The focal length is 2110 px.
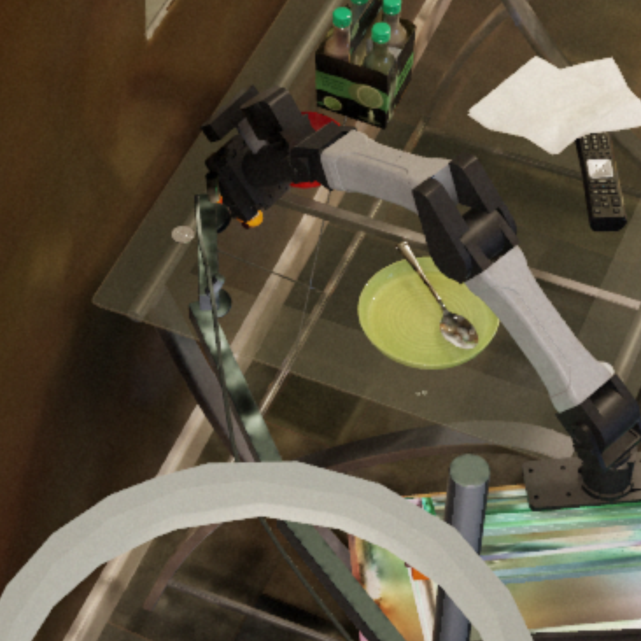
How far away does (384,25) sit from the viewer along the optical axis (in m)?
2.895

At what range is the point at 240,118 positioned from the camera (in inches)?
107.77

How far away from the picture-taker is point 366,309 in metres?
2.784

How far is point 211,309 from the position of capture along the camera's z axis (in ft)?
7.422

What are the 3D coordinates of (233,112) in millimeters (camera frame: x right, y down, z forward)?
(-112, -269, 2732)

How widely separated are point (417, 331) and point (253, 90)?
0.382m

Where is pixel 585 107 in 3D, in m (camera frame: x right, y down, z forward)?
(0.378, -0.303, 3.008)

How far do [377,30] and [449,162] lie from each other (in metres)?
0.443

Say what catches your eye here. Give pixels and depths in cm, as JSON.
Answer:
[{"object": "white paper napkins", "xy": [540, 88], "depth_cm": 305.4}, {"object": "black remote control", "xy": [605, 197], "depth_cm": 288.6}]

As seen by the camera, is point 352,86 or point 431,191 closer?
point 431,191

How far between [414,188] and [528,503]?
0.421 meters

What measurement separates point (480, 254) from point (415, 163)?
0.139 metres

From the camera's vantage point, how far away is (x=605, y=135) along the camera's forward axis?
116.55 inches

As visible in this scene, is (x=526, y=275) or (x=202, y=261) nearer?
(x=202, y=261)

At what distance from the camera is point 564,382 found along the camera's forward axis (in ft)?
8.190

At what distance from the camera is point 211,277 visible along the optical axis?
2.212 metres

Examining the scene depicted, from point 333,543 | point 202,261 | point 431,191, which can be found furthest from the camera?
point 333,543

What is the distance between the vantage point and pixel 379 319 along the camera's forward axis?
277.6 cm
